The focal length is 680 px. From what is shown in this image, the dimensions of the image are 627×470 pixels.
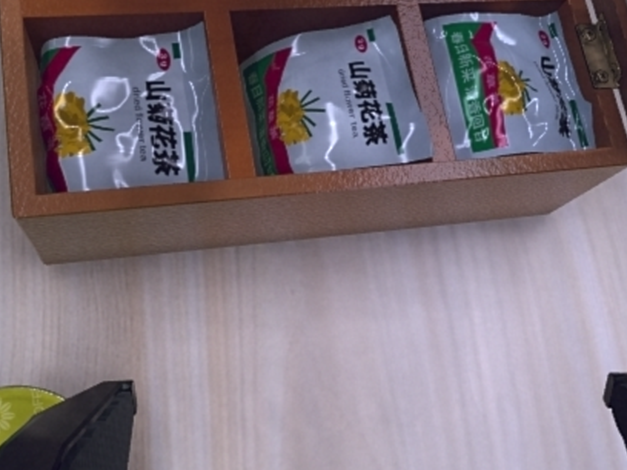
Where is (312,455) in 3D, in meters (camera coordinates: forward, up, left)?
(0.226, -0.074, 0.000)

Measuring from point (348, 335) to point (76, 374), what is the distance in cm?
9.4

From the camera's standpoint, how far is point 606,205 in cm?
28.1

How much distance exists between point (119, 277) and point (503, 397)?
0.471ft

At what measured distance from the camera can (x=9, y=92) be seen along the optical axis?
187mm

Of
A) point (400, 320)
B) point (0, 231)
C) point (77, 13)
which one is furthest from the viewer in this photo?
point (400, 320)

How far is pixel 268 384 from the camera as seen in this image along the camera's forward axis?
0.229m

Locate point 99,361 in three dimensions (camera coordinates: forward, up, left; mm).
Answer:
(219, -42, 71)

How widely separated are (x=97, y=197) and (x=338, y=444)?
0.116 meters

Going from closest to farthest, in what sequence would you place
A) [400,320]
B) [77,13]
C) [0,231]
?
[77,13] → [0,231] → [400,320]

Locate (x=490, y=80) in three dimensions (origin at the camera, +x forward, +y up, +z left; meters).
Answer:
(0.225, 0.050, -0.058)

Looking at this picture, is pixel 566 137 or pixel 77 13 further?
pixel 566 137

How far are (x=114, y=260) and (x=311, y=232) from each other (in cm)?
6.9

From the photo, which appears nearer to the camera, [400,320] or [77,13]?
[77,13]

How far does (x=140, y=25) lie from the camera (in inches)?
8.24

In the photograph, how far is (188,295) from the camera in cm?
23.2

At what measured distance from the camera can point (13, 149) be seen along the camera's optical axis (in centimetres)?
18.2

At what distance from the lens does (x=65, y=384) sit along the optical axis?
0.215 meters

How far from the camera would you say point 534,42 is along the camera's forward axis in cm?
24.0

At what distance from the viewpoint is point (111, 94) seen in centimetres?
20.3

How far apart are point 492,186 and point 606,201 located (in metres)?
0.084

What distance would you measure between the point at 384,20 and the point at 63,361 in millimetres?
156

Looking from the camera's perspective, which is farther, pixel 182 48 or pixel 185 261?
pixel 185 261
